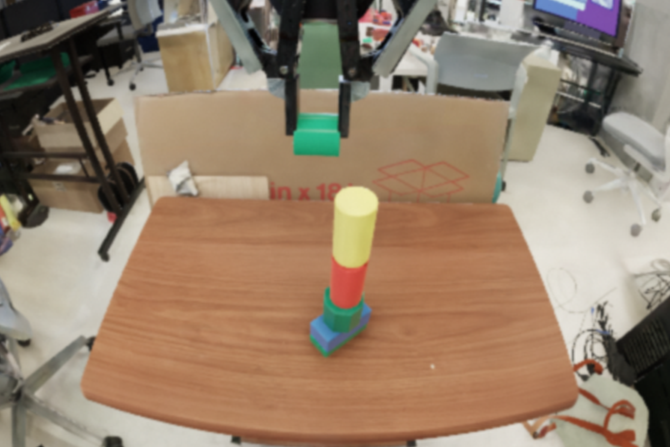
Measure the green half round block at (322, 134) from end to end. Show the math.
Real size: about 2.9 cm
Edges: (293, 134), (339, 134)
Size in the image = 339 - 293 = 46 px
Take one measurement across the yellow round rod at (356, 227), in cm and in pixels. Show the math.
Real size: about 2.9 cm
Edges: (334, 226), (374, 228)
Size in the image = sqrt((374 - 334)^2 + (228 - 226)^2) = 40 px
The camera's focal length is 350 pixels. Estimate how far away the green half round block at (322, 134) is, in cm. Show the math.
Depth = focal length * real size / size in the image = 350 * 2.9 / 46 = 22.1 cm
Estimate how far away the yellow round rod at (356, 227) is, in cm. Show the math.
Depth = focal length * real size / size in the image = 350 * 2.9 / 40 = 25.4 cm
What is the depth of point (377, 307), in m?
0.393
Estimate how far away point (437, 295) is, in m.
0.402
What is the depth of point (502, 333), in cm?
35.4
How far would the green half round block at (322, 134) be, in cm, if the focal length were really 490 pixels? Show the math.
Depth = focal length * real size / size in the image = 490 * 2.9 / 46 = 30.9 cm
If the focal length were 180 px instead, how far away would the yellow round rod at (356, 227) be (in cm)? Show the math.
Depth = focal length * real size / size in the image = 180 * 2.9 / 40 = 13.1 cm
